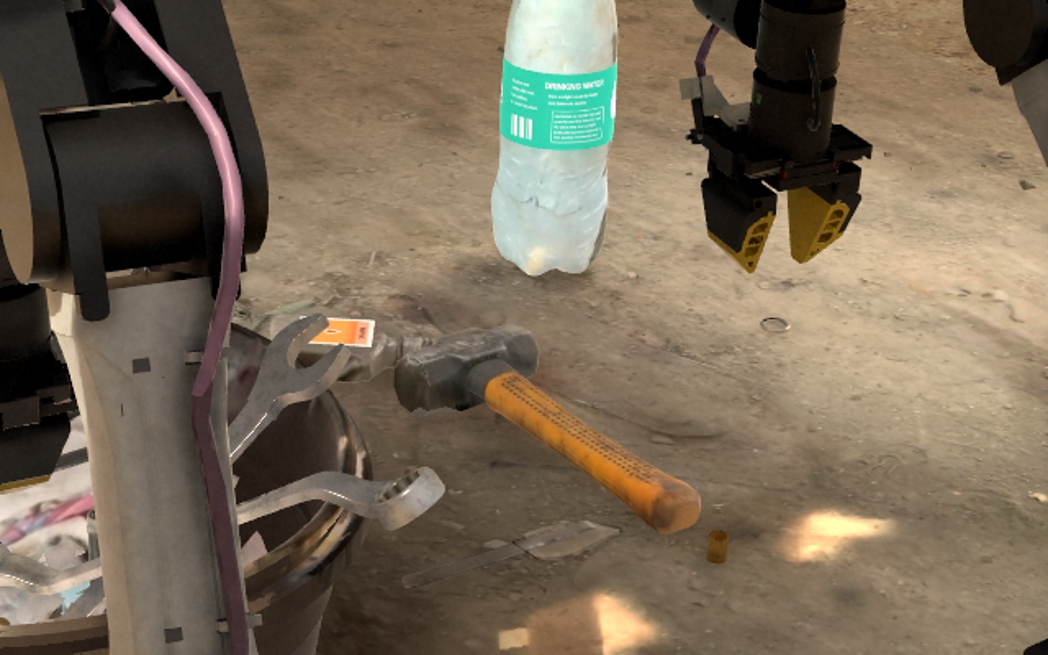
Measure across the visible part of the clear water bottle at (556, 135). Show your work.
True size ≈ 8.3 cm
Opposite edges: (499, 131), (612, 140)
Size in pixels = sqrt((612 - 499)^2 + (140 - 131)^2) = 113 px
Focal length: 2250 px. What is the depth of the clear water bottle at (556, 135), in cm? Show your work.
Depth = focal length * true size / size in pixels = 2250 * 8.3 / 113 = 165.3 cm
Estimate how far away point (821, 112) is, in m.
1.526
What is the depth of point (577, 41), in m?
1.598
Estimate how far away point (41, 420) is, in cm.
117.6
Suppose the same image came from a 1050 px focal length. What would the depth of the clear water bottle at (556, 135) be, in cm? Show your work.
Depth = focal length * true size / size in pixels = 1050 * 8.3 / 113 = 77.1 cm
